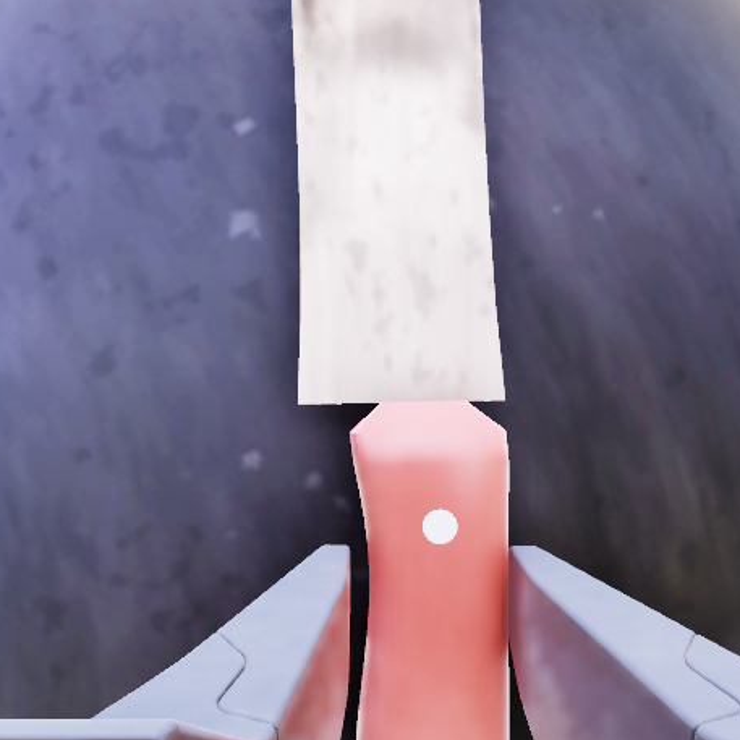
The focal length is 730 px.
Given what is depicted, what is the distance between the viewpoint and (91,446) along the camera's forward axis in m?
0.117

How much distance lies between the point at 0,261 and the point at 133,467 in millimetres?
40

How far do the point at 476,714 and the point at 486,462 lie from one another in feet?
0.117

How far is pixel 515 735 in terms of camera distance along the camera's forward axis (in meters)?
0.119

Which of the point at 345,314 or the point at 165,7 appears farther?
the point at 165,7

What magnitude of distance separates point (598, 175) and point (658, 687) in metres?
0.092

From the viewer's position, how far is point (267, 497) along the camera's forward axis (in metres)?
0.115

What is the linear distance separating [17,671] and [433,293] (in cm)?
9.3

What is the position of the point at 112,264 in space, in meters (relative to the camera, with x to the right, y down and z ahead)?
(-0.041, -0.016, 0.120)

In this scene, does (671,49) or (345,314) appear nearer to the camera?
(345,314)

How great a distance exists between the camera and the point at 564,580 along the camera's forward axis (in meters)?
0.088

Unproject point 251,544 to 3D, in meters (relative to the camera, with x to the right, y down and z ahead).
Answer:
(-0.019, 0.028, 0.115)

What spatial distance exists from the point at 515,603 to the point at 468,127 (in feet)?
0.222

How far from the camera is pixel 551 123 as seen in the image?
129 mm

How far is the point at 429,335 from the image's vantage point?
108mm

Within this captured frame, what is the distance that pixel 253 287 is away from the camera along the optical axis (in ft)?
0.389

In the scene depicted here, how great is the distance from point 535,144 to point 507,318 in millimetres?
30

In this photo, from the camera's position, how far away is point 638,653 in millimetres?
67

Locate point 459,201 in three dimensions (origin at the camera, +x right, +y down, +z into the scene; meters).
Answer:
(0.013, -0.024, 0.109)

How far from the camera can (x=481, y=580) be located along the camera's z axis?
0.324 ft

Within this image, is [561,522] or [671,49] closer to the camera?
[561,522]
